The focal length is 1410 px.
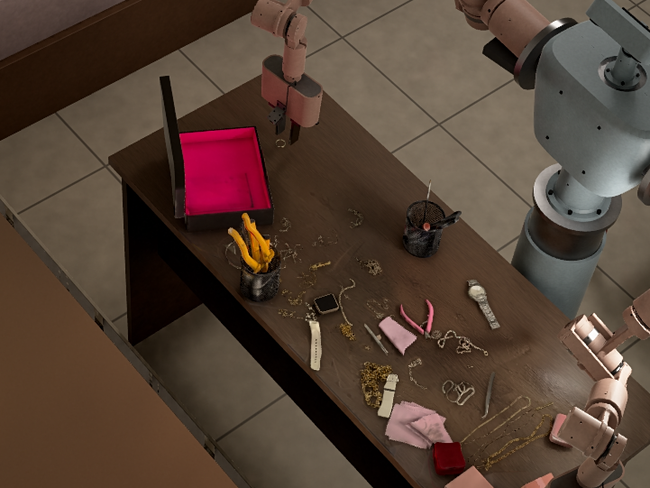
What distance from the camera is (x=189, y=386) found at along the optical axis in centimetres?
364.0

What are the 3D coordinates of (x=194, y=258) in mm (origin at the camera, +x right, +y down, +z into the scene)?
(-305, 34, 3294)

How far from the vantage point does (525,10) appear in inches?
110.01

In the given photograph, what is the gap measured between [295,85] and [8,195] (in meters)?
1.292

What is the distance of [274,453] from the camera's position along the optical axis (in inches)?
139.59

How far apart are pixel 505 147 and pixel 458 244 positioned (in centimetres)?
123.9

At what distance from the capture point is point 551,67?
2.651 metres

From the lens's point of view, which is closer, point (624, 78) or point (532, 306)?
point (624, 78)

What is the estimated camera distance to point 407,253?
303.0 cm

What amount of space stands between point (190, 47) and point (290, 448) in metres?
1.425

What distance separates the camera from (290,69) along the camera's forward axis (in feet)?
9.683

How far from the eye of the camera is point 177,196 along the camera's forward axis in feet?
9.529

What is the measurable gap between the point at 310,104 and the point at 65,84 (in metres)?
1.345

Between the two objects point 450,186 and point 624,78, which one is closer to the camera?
point 624,78

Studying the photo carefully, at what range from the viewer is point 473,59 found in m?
4.449

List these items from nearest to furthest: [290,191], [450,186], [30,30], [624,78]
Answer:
1. [624,78]
2. [290,191]
3. [30,30]
4. [450,186]

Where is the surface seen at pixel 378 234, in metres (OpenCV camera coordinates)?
(0.115, -0.019, 3.052)
